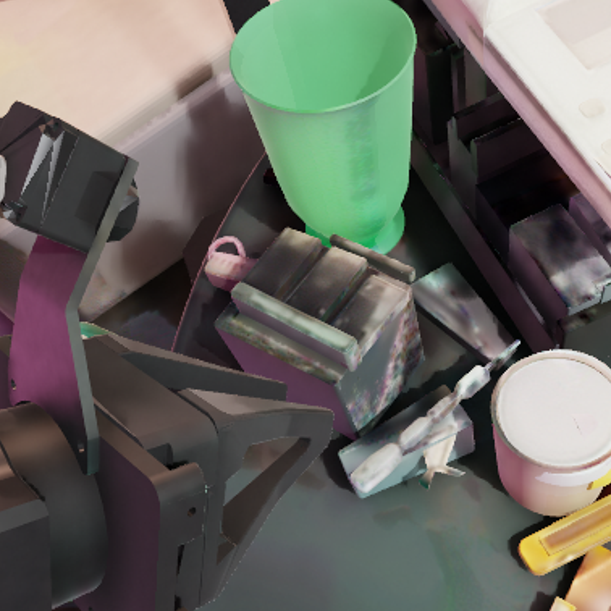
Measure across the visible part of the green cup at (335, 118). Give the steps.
Actual size ≈ 7.5 cm
Edge pixels: (252, 114), (411, 123)
Size in pixels = sqrt((411 - 252)^2 + (123 - 114)^2) = 159 px
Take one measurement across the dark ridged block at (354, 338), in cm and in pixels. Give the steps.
Actual size ≈ 10.0 cm
Edge pixels: (253, 265), (410, 378)
Size in pixels = sqrt((410 - 253)^2 + (378 - 265)^2) = 193 px
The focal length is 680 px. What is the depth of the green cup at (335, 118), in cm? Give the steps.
Depth = focal length * actual size / size in pixels = 680 * 7.5 / 159 = 32.1 cm
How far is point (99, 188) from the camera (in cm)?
15.8
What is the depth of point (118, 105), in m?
1.220
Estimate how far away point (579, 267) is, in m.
0.301
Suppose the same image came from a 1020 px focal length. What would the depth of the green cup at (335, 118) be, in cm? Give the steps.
Depth = focal length * actual size / size in pixels = 1020 * 7.5 / 159 = 48.1 cm
